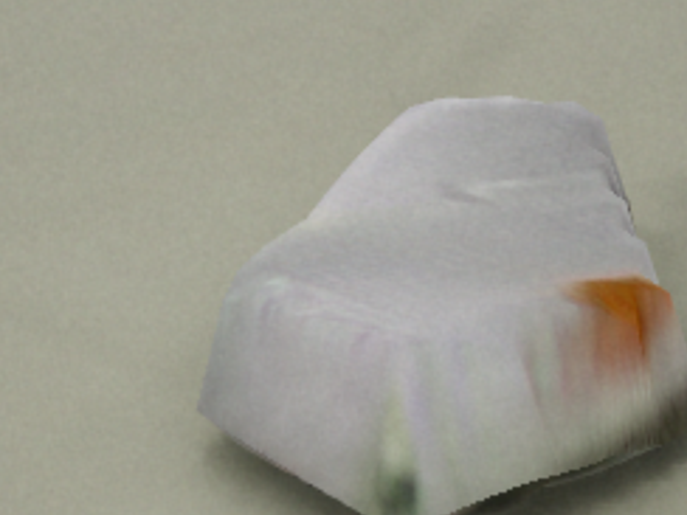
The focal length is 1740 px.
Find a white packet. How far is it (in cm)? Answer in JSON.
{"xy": [505, 375], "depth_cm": 19.8}
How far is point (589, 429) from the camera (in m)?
0.206
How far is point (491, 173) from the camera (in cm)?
24.5
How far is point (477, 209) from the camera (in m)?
0.233
